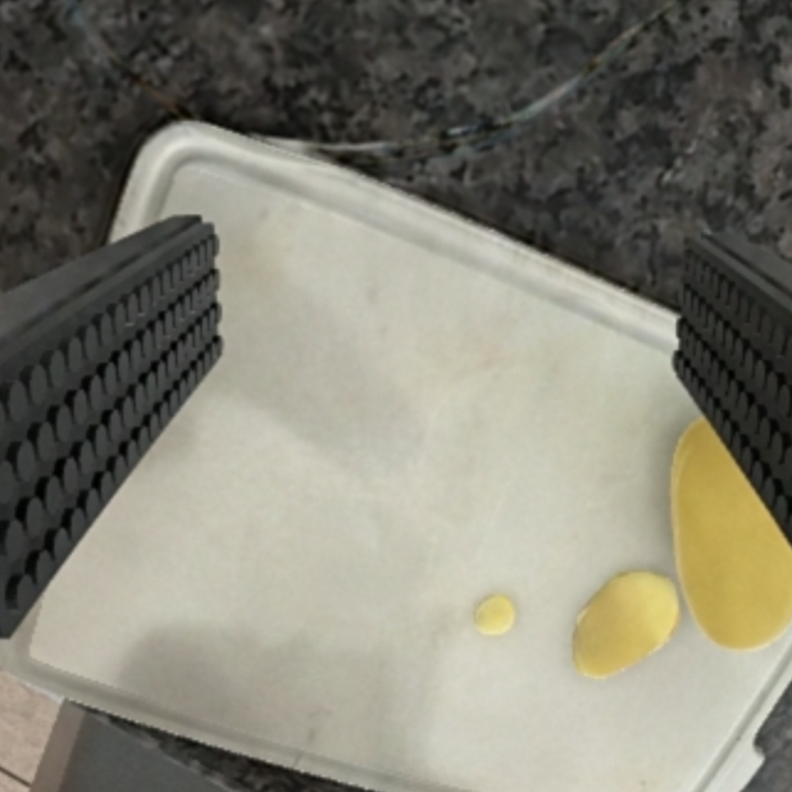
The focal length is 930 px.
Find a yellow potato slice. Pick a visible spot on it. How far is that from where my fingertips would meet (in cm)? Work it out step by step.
Where the fingertips would meet: pixel (449, 288), depth: about 13.2 cm
Yellow potato slice: pixel (605, 650), depth: about 40.8 cm
Ahead = object depth - fingertip depth = 40.8 - 13.2 = 27.6 cm
Right of the fingertips: about 8.2 cm
Down from the fingertips: about 12.0 cm
Total distance = sqrt(ahead^2 + right^2 + down^2) = sqrt(27.6^2 + 8.2^2 + 12.0^2) = 31.2 cm
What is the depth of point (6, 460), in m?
0.065
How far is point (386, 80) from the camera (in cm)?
32.4
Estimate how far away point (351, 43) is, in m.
0.318
